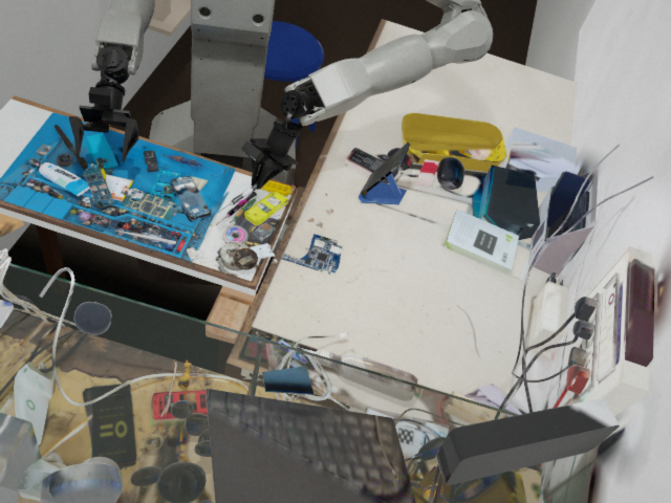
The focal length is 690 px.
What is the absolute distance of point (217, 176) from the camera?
5.482ft

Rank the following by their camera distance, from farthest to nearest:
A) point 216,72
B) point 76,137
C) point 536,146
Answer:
1. point 536,146
2. point 216,72
3. point 76,137

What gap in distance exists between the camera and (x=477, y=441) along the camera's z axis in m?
0.95

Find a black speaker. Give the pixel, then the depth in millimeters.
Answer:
(549, 439), 977 millimeters

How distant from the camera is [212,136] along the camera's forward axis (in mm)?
1919

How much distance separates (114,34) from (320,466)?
107.0cm

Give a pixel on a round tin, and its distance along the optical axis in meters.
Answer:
(228, 247), 1.519 meters

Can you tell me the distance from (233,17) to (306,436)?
0.99 m

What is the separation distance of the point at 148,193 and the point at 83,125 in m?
0.21

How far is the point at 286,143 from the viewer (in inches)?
60.52

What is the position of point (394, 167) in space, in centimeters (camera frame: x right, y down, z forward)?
(13.7, -19.5, 158.8)

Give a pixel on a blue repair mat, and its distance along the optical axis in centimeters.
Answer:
(20, 175), 156.5 centimeters

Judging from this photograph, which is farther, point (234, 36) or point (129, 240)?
point (234, 36)

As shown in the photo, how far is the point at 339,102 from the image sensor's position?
4.916ft

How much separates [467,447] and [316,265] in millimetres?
694

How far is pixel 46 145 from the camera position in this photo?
1.63 meters

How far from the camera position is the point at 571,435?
3.252ft

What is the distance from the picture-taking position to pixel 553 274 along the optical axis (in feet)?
5.29

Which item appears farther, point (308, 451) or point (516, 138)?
point (516, 138)

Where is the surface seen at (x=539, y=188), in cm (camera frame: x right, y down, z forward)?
(54.4, -16.9, 183.2)
